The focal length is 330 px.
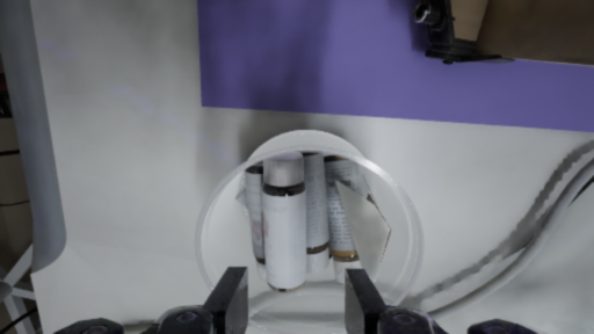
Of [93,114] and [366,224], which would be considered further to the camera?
[93,114]

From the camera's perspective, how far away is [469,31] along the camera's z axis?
6.70 inches

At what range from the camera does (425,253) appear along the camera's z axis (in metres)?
0.256

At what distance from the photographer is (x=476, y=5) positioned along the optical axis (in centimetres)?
16.6

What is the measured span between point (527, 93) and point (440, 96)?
0.055m

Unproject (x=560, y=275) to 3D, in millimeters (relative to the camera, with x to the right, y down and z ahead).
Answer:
(207, 85, 258)

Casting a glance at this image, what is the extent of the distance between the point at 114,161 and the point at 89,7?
9.9cm

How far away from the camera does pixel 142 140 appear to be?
0.747ft

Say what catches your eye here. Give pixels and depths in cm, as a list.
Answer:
- white cable (562,200): 22.1 cm
- paper slip (370,220): 18.8 cm
- small bottle (287,241): 17.4 cm

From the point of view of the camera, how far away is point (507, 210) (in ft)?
0.791

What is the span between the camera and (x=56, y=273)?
0.269m

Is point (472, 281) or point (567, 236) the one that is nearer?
point (567, 236)

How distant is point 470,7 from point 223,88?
0.145 m

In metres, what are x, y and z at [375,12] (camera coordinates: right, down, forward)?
(0.046, -0.092, 0.195)

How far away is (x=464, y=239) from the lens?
0.251 m

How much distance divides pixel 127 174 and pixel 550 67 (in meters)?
0.289

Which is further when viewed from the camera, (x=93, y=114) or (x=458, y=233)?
(x=458, y=233)

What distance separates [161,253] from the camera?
0.261m
